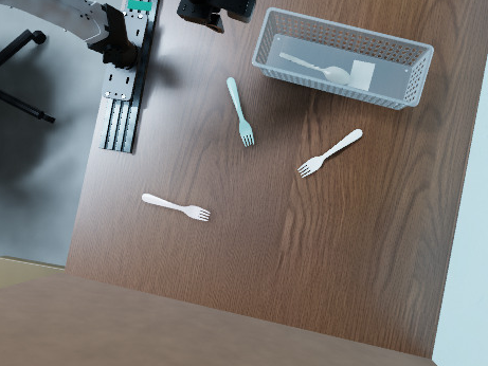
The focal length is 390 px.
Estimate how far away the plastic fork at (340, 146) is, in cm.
85.3
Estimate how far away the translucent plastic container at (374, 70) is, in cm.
78.0
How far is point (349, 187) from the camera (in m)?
0.85
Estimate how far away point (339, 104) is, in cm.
85.9
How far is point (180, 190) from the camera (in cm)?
88.5
